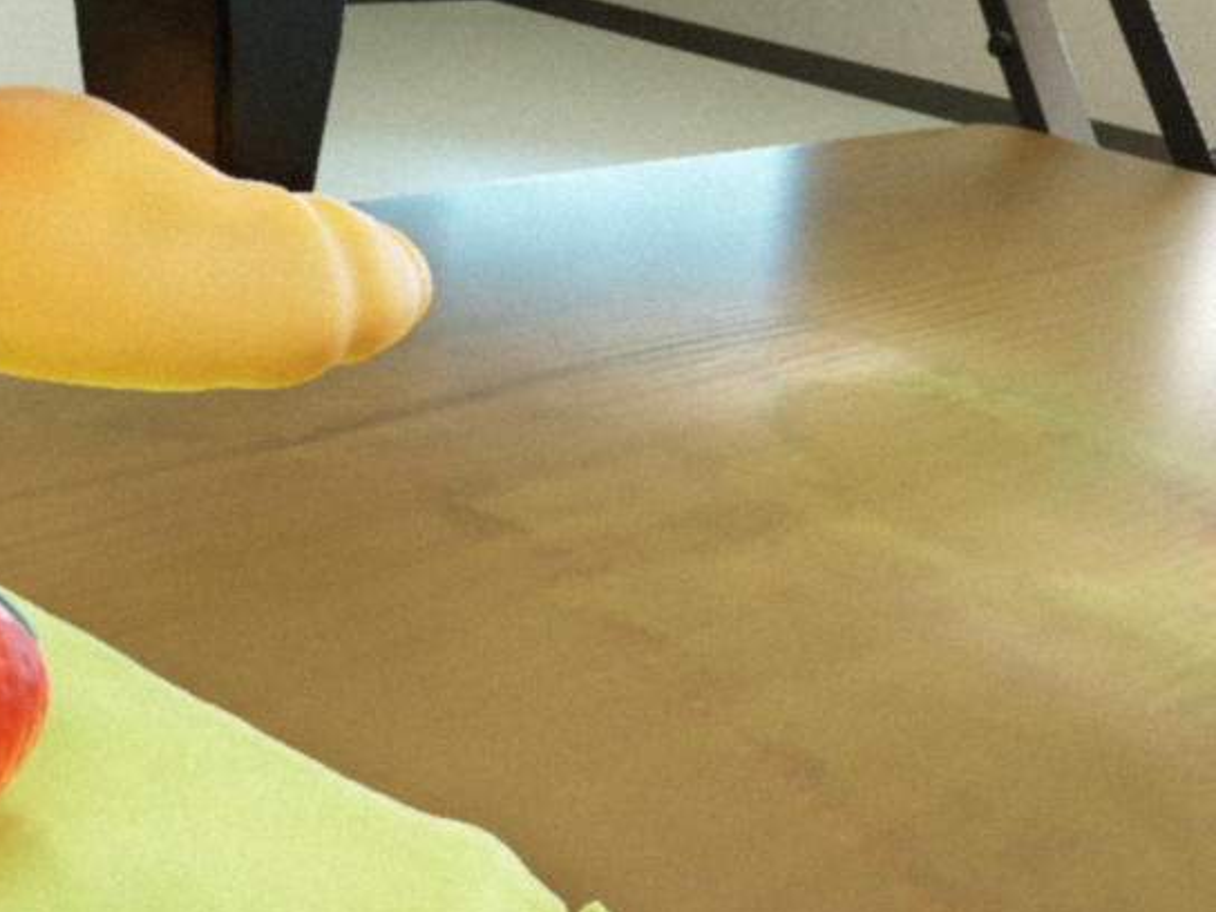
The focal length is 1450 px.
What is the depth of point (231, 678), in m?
0.209
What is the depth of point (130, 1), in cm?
14.6
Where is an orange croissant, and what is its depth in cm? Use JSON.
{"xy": [267, 267], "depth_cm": 12.9}
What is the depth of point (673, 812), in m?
0.187
